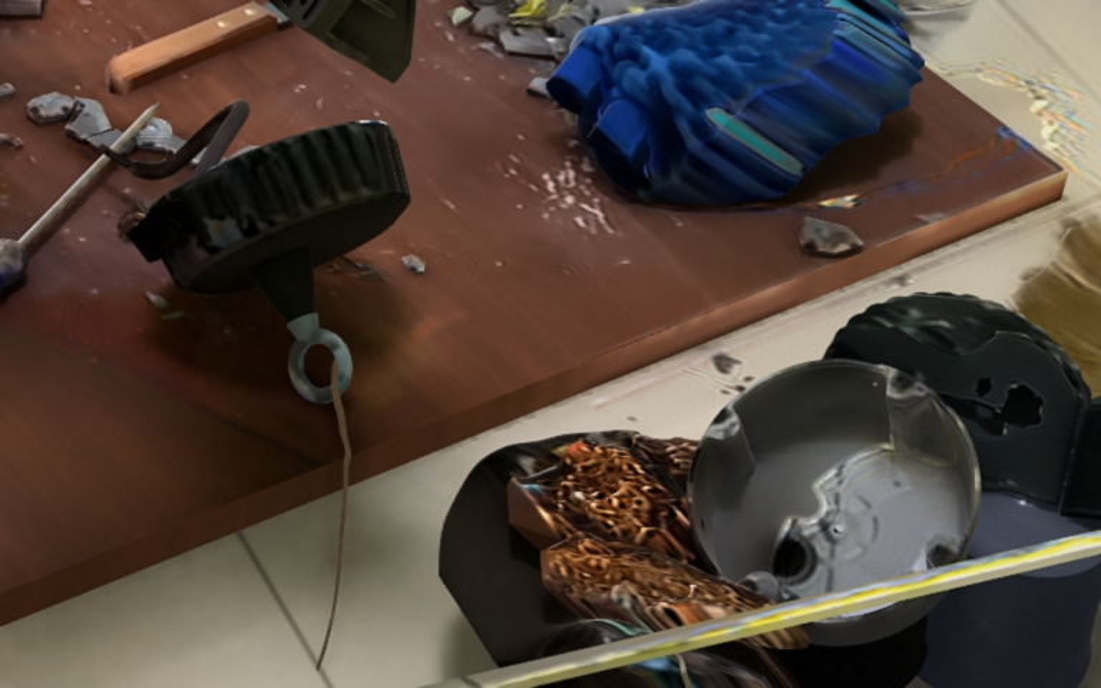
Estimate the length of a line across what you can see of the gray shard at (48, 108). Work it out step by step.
True size ≈ 2.6 cm
Opposite edges: (27, 114), (74, 101)
Size in pixels = √((74 - 27)² + (114 - 101)²) = 49 px
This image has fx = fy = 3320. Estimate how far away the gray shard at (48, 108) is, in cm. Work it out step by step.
Depth = focal length · true size / size in pixels = 3320 · 2.6 / 49 = 176.2 cm
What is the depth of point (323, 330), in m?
1.56
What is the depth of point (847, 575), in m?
1.44
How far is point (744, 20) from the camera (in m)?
1.75
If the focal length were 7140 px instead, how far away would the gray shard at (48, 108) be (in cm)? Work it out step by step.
Depth = focal length · true size / size in pixels = 7140 · 2.6 / 49 = 378.9 cm
